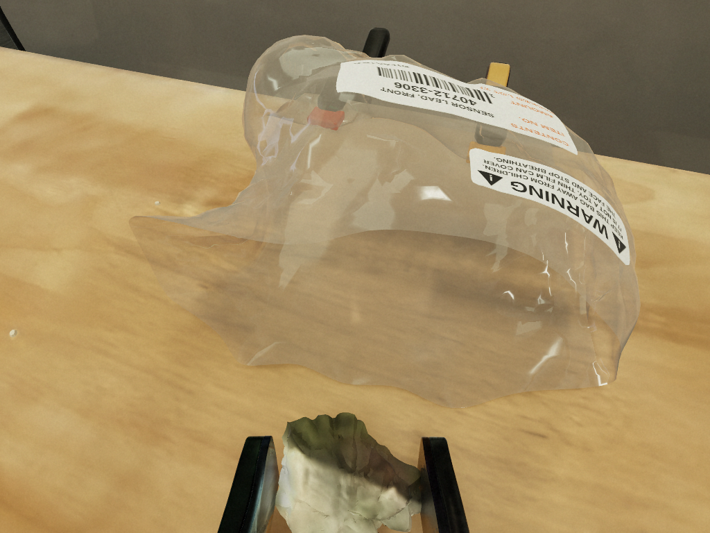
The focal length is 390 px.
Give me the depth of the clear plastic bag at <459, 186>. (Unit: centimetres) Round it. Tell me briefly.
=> Close to 14 cm.
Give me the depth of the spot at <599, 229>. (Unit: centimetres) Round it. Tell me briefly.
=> Close to 15 cm.
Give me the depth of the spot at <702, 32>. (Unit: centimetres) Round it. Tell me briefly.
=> Close to 43 cm.
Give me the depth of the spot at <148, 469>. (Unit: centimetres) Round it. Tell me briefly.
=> Close to 17 cm.
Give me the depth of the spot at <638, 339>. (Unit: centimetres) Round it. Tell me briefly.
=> Close to 20 cm.
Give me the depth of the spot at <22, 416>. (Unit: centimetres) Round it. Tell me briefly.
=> Close to 18 cm.
